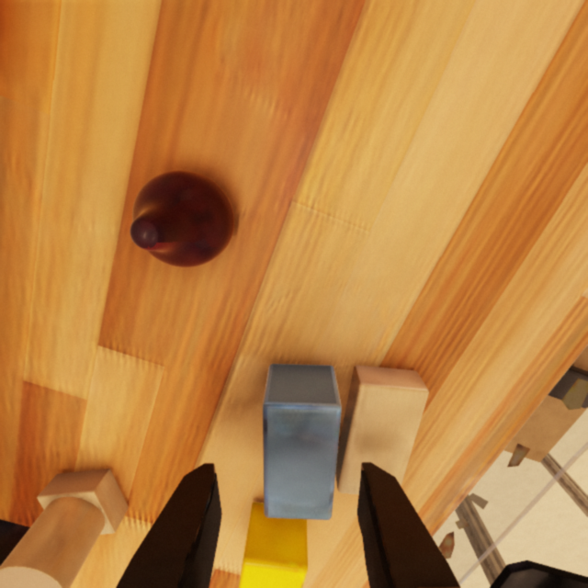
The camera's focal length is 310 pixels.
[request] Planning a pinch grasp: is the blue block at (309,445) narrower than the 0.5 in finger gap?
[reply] no
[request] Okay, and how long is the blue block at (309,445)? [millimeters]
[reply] 65 mm
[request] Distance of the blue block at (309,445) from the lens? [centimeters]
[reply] 11.9 cm
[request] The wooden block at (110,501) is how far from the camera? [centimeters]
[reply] 16.0 cm
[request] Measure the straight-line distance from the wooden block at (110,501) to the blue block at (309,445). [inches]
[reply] 4.7 in
